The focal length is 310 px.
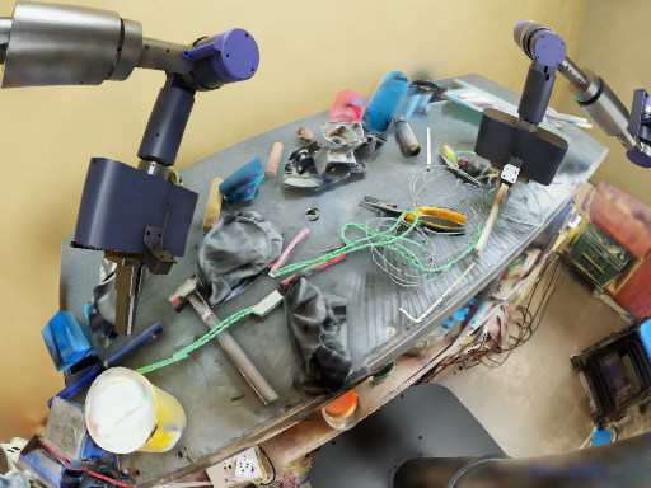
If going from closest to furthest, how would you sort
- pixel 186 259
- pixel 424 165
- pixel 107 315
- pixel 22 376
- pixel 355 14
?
pixel 107 315, pixel 186 259, pixel 424 165, pixel 355 14, pixel 22 376

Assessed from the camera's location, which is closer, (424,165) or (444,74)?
(424,165)

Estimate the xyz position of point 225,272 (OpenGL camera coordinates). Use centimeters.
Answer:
(-16.7, -4.8, -50.1)

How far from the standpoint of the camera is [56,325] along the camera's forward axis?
367 mm

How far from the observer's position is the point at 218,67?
0.262 meters

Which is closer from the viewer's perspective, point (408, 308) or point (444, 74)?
point (408, 308)

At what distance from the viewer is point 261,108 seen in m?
0.798

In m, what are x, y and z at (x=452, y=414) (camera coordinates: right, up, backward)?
(0.428, -0.579, -0.882)

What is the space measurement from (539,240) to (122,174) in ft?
3.761

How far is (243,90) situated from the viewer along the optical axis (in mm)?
732

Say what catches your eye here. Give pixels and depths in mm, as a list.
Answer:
- blue block (69, 350): 364 mm
- long tan tube (491, 223): 517 mm
- dark grey rag (307, 308): 428 mm
- yellow tub (163, 431): 298 mm

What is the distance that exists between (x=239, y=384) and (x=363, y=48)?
0.944m

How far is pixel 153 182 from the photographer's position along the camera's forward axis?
0.283 meters

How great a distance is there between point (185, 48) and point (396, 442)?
43.26 inches

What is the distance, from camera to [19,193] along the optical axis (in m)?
0.505

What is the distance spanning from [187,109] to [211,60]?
0.236 feet

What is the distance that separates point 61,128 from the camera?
50.2 cm

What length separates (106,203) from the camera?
0.759 ft
